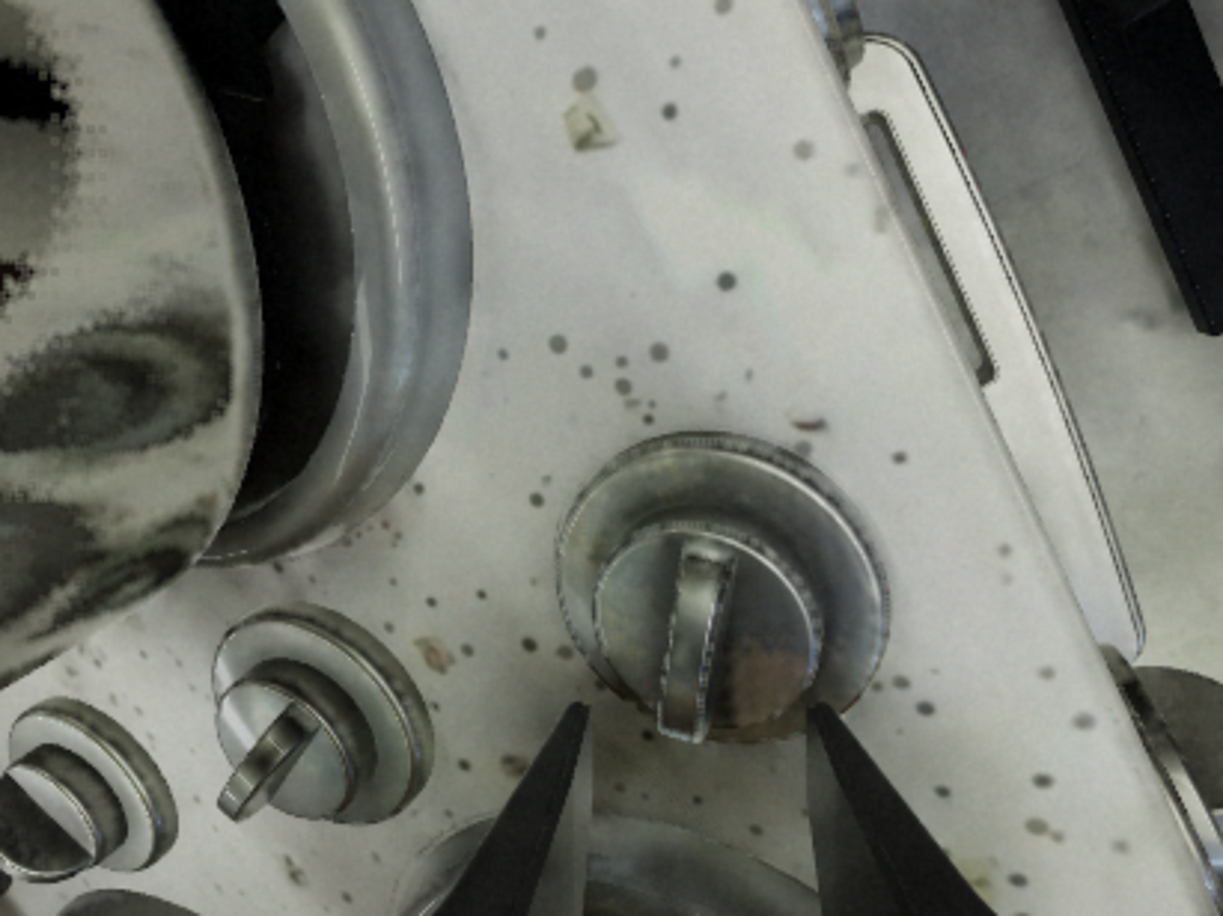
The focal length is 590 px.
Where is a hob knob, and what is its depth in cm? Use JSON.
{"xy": [688, 578], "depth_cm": 7.5}
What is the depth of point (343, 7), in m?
0.075
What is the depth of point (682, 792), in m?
0.108
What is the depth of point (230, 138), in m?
0.081
